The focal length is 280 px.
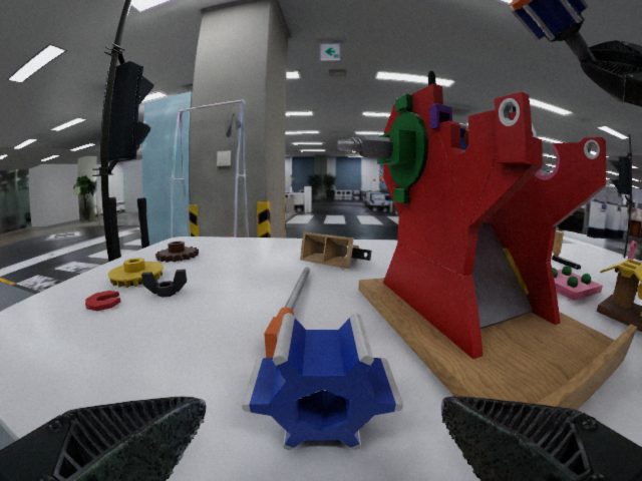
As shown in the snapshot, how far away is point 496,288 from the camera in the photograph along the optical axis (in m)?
0.219

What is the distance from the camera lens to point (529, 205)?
0.705 ft

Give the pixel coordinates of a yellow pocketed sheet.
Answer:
(630, 265)

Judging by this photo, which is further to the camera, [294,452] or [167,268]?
[167,268]

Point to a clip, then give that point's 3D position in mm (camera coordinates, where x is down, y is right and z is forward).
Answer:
(96, 304), at (72, -252, 233)

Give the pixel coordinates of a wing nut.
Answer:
(172,287)

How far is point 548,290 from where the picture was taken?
192mm

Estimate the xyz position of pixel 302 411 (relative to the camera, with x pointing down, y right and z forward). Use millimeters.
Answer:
(80, -9, 112)

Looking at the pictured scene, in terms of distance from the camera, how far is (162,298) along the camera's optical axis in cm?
28.4

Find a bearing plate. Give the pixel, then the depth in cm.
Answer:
(408, 137), 21.6 cm

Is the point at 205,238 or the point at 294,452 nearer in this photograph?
the point at 294,452

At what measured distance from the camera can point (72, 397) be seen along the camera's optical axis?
0.359 ft

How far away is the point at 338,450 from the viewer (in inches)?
4.37

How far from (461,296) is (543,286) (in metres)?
0.112

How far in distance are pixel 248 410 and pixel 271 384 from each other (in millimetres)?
17

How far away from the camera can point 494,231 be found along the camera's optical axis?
26.5cm

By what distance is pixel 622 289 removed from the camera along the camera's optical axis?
18.8cm

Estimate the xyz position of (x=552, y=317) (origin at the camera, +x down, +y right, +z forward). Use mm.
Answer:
(70, 212, 185)

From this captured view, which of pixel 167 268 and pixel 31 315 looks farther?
pixel 167 268

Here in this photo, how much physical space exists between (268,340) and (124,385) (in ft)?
0.366

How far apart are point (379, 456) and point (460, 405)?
0.060 meters
